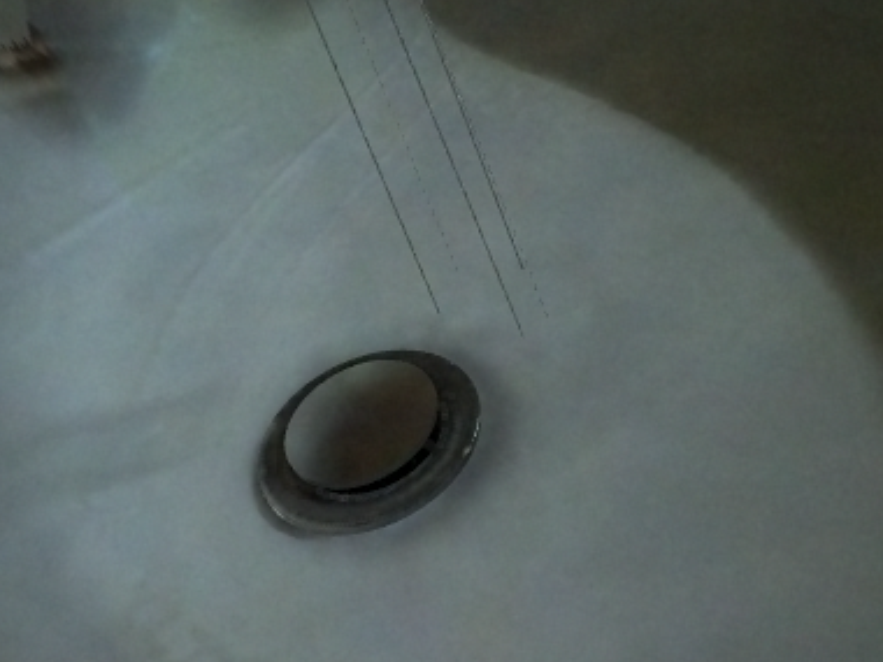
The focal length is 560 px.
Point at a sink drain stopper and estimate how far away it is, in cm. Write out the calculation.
Pixel: (342, 437)
Endpoints: (290, 466), (436, 393)
Span in the image = √((436 - 290)² + (466 - 393)²) = 163 px
Physical span ≈ 3.8 cm
Distance = focal length × physical span / span in the image = 560 × 3.8 / 163 = 13.1 cm
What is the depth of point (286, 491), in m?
0.128
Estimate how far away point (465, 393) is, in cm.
14.1
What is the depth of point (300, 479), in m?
0.131
